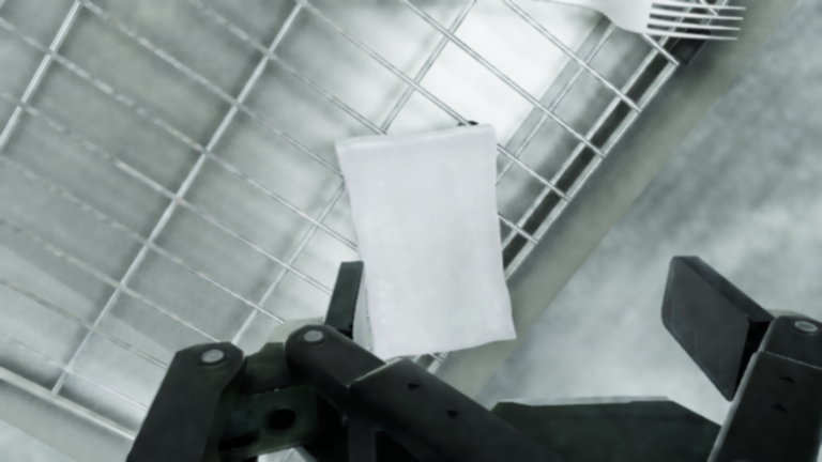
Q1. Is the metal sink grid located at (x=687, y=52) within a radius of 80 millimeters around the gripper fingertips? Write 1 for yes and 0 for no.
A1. 0

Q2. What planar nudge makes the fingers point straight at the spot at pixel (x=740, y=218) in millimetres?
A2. Right: 94 millimeters, up: 1 millimeter

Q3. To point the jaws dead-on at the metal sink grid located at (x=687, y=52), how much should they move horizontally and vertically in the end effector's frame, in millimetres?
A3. Right: 103 millimeters, up: 55 millimeters

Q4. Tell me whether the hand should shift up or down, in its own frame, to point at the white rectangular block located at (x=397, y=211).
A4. Down

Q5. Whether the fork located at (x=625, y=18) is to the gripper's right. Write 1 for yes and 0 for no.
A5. 1

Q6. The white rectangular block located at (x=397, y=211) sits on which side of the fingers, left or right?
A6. Left

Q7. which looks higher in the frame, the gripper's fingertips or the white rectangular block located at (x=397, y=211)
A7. The white rectangular block located at (x=397, y=211)

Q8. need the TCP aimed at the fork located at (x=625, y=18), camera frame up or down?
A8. Up

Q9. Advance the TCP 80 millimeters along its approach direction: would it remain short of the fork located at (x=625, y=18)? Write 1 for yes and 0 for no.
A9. 1

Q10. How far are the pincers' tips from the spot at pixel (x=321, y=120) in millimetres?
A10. 153 millimeters

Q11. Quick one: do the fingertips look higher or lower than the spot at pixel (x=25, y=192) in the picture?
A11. Lower

